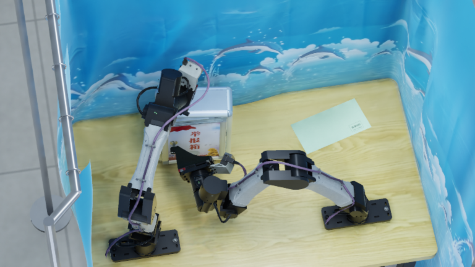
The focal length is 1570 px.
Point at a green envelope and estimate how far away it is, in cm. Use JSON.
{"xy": [349, 120], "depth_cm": 472.2}
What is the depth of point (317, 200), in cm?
459.5
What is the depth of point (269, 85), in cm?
466.5
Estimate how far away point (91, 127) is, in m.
4.678
